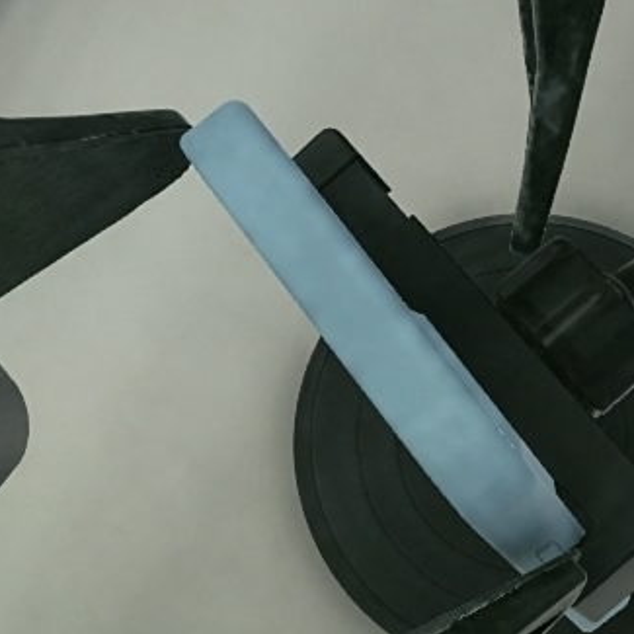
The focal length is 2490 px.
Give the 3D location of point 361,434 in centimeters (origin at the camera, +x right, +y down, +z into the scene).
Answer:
(1.1, 2.8, 60.1)

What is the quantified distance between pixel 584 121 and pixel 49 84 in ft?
0.446

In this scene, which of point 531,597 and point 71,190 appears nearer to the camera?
point 531,597

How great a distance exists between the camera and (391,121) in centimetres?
63.1

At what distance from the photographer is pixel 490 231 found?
0.609 m

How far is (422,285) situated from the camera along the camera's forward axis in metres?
0.415

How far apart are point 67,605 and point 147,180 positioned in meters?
0.229

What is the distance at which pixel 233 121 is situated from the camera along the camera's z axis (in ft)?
1.196

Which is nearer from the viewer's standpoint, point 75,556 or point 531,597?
point 531,597

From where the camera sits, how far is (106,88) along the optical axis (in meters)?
0.635

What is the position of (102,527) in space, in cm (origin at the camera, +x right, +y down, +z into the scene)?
(-5.3, 5.2, 61.7)

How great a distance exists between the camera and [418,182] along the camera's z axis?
24.74 inches

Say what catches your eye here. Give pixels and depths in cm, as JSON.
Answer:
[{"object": "light blue phone", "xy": [445, 389], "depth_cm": 34.6}]

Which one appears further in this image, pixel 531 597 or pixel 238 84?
pixel 238 84

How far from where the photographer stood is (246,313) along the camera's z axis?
62.4 centimetres

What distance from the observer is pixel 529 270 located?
0.412 metres

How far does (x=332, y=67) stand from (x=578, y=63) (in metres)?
0.215

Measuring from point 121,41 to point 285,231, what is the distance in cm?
28.9
